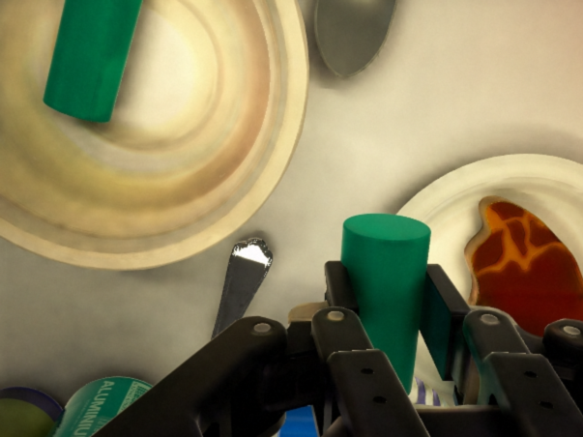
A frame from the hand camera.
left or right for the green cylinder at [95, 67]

left

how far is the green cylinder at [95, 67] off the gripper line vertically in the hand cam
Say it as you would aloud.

three inches up

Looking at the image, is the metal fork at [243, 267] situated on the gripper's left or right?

left

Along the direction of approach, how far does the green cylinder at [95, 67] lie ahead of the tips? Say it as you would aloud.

three inches

